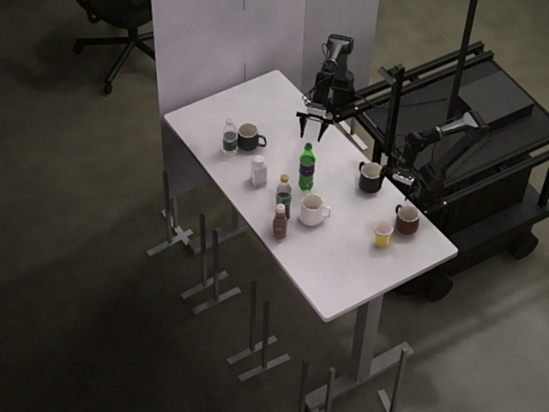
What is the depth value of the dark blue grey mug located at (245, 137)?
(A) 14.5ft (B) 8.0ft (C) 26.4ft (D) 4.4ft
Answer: (A) 14.5ft
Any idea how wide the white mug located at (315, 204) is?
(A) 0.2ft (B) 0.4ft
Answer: (B) 0.4ft
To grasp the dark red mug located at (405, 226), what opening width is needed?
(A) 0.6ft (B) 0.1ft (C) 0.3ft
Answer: (C) 0.3ft
